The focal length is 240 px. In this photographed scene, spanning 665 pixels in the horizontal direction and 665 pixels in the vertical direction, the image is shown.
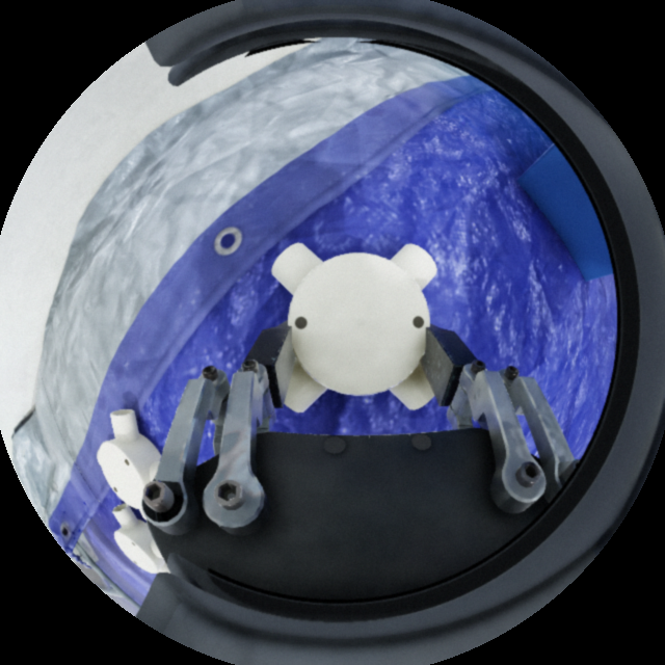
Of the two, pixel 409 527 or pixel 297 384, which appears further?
pixel 297 384

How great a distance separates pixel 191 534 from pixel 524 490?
0.06 metres

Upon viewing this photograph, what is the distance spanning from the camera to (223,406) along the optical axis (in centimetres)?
6.8

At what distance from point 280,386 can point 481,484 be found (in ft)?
0.23

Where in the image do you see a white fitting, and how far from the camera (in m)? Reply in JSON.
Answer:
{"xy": [355, 337], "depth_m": 0.105}

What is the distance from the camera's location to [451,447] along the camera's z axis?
0.04 m

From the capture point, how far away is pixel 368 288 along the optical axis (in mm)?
106

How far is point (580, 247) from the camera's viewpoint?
0.442ft

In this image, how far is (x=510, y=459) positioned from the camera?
0.106 feet

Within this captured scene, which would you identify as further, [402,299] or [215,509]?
[402,299]

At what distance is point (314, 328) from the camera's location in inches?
4.17

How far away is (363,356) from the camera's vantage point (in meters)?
0.10

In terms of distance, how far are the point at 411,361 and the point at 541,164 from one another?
0.23 metres

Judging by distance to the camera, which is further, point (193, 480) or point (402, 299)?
point (402, 299)

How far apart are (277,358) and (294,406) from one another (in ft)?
0.15

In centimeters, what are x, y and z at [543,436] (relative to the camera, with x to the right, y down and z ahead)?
(4.9, 2.4, 3.6)

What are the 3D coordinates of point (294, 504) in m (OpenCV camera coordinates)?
(-0.007, 0.030, 0.034)

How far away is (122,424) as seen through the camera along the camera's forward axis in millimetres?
133
